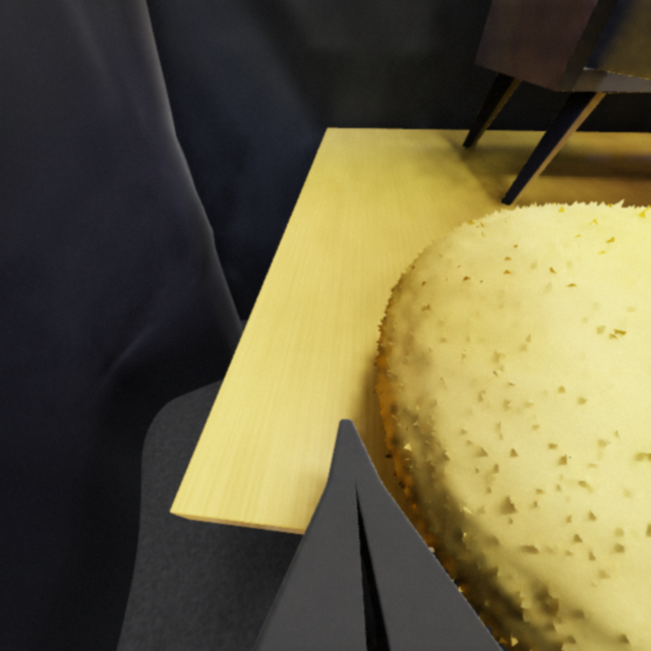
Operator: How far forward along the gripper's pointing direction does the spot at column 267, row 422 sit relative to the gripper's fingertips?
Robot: Around 0.036 metres
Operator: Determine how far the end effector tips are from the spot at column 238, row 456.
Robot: Around 0.079 metres
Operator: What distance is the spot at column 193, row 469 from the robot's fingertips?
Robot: Around 0.097 metres
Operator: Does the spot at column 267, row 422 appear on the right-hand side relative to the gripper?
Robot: Nope
